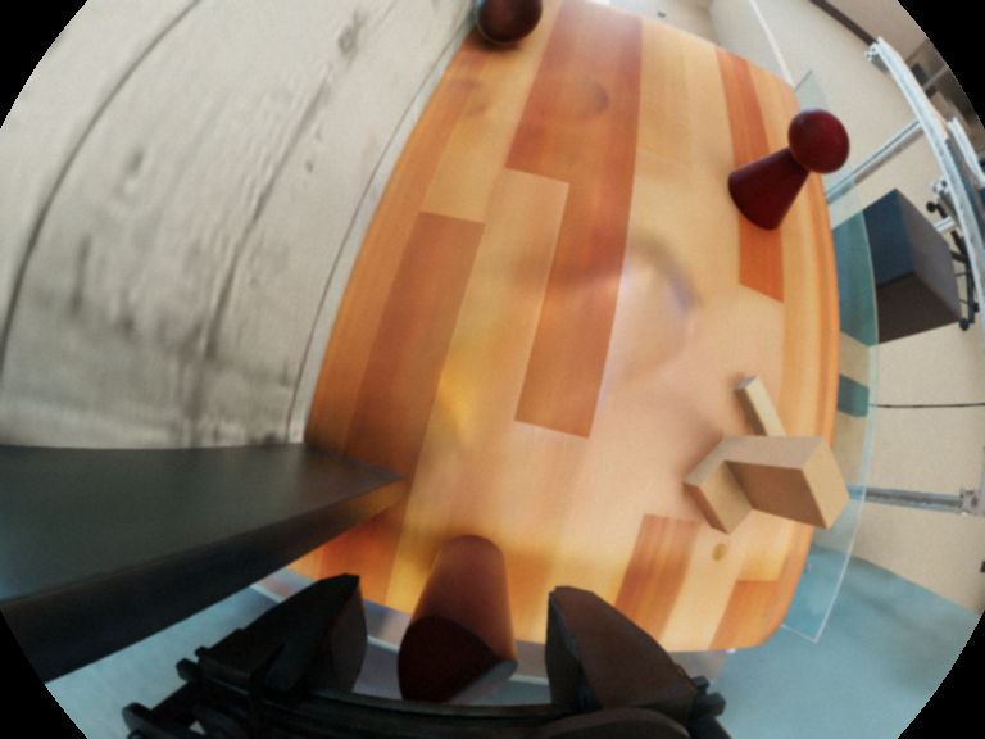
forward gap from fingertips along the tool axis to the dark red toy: 3.1cm.
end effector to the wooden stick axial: 3.8cm.
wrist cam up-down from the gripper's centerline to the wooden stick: 6.4cm up.
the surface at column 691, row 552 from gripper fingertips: 10.5cm.
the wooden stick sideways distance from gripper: 11.6cm to the right.
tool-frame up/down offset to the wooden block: 3.7cm up.
